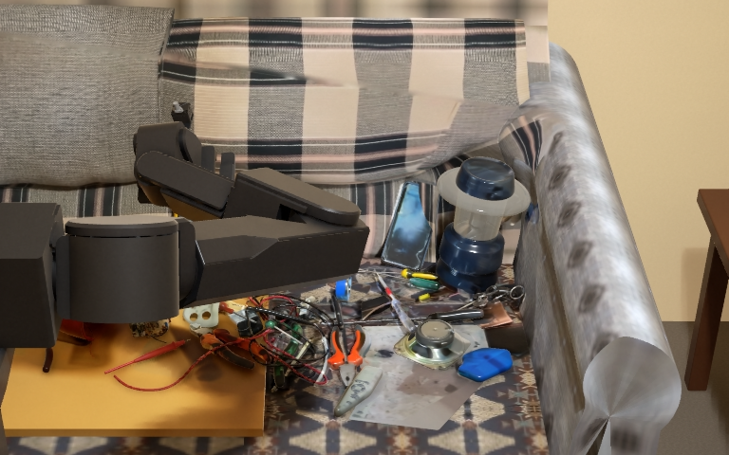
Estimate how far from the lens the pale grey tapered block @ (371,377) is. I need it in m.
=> 2.09 meters
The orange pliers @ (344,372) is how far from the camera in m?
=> 2.12 meters
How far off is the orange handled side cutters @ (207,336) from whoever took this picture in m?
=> 2.16 meters
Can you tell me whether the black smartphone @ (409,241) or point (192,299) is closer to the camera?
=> Point (192,299)
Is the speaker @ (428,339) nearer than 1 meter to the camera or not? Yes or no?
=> No
